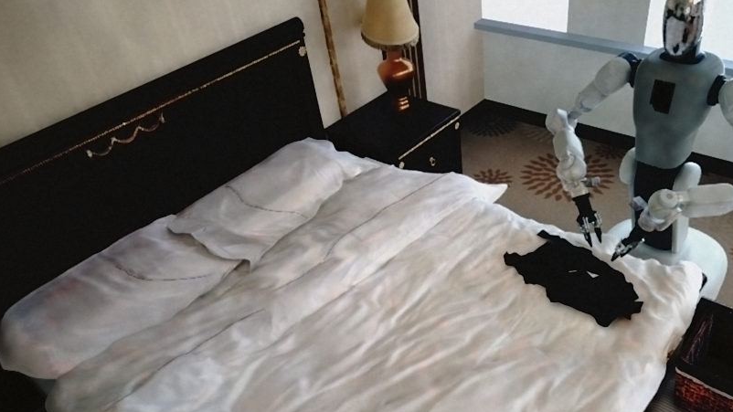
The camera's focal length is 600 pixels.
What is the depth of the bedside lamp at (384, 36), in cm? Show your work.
Real size ≈ 30.4 cm
Opposite edges: (361, 36), (418, 36)
Size in pixels = 418 - 361 = 57 px
Distance = focal length · real size / size in pixels = 600 · 30.4 / 57 = 320.0 cm
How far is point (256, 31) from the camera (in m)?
2.794
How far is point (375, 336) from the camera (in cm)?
209.8
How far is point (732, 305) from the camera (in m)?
2.849
